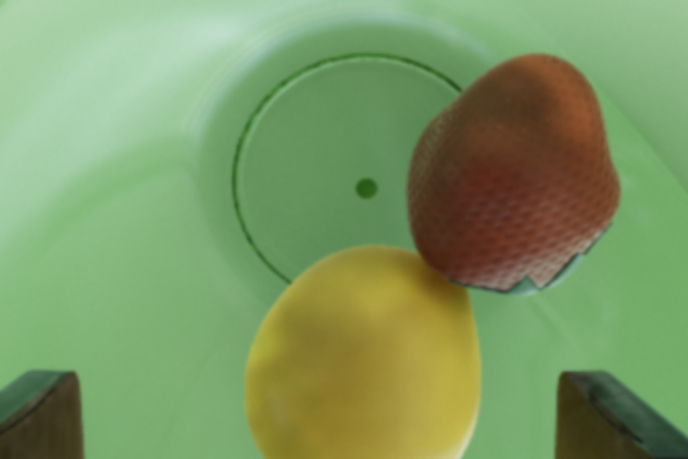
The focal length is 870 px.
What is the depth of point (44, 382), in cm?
10.8
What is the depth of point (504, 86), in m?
0.17
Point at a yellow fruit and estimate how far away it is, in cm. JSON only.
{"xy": [333, 358], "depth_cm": 17.7}
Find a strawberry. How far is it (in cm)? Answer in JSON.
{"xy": [516, 155], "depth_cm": 16.3}
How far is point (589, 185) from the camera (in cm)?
16.7
